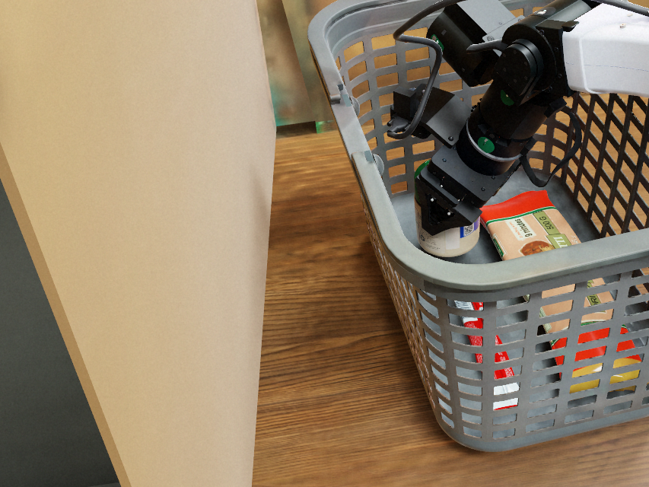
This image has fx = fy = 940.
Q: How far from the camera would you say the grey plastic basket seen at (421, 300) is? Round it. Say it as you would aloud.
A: Ninety-seven centimetres
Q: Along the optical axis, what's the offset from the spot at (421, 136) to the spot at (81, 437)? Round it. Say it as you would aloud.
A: Ninety-six centimetres
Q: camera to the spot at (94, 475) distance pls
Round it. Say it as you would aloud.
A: One hundred eighty centimetres
